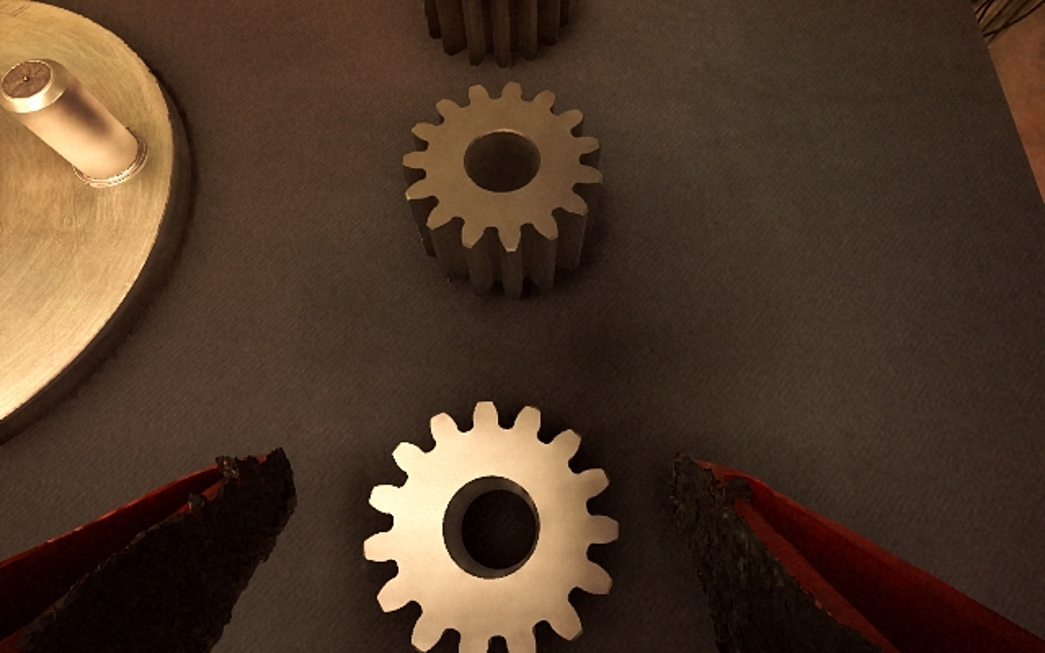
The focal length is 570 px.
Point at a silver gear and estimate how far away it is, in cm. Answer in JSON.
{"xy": [474, 193], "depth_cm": 11.5}
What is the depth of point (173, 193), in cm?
13.8
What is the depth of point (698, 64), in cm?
15.9
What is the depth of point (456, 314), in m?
0.133
